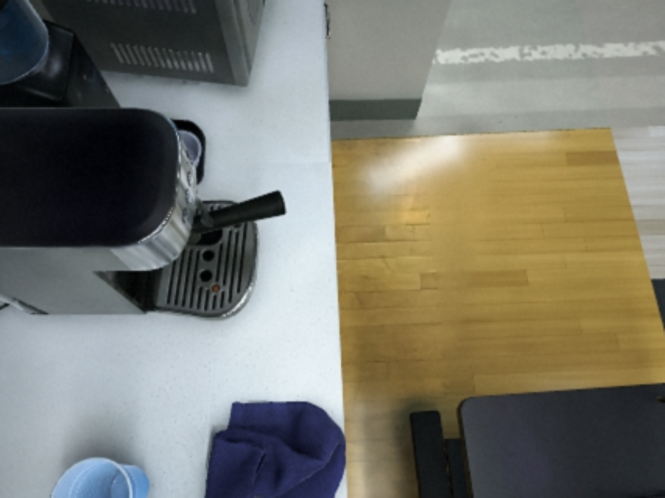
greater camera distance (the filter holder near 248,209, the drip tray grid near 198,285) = drip tray grid
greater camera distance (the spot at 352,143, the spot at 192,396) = spot at 352,143
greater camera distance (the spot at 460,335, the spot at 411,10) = spot at 460,335
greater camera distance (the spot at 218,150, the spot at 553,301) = spot at 553,301
